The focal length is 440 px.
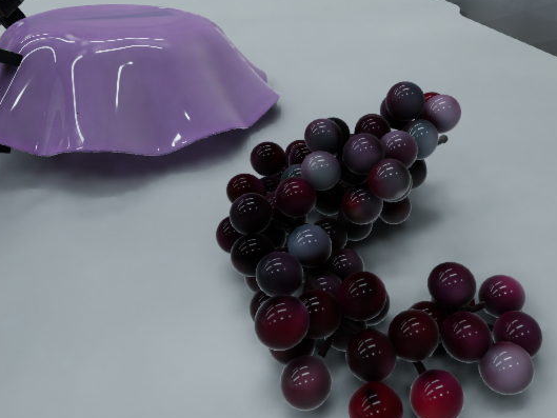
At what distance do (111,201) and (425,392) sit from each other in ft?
0.709

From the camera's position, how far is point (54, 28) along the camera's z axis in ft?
0.979

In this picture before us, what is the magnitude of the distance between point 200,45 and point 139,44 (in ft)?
0.134

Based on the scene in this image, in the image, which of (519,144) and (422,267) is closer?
(422,267)

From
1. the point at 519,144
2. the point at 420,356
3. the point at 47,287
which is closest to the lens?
the point at 420,356

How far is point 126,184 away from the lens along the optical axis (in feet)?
0.966

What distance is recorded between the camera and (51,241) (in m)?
0.256

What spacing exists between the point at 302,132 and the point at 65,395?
22.1 centimetres

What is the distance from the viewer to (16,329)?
0.681 feet

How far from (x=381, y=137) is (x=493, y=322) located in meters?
0.095

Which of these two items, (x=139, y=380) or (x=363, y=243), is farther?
(x=363, y=243)

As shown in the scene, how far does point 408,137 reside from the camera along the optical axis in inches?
7.21

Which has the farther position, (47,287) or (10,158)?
(10,158)

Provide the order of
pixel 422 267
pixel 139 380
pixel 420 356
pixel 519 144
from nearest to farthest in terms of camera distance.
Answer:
pixel 420 356 → pixel 139 380 → pixel 422 267 → pixel 519 144

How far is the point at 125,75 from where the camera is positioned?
28.4 centimetres

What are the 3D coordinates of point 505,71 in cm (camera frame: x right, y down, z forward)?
(21.6, -13.1, 38.6)

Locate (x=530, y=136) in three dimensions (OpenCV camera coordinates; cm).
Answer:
(18.1, -5.2, 28.8)

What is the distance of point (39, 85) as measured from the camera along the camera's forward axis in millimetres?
289

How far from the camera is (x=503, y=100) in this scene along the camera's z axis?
0.337m

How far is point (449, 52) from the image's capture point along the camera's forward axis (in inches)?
17.30

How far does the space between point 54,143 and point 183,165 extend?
0.073 m

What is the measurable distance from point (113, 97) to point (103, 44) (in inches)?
1.32

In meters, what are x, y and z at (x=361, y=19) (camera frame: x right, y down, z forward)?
(0.112, -0.246, 0.563)
